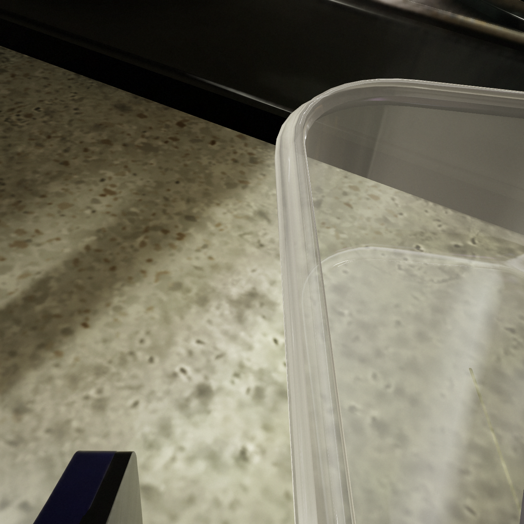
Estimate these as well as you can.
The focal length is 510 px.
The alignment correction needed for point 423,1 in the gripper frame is 6 cm to the right and 11 cm up.
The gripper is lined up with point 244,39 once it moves 2 cm to the left and 9 cm up.
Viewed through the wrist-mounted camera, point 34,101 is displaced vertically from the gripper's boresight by 7 cm up.
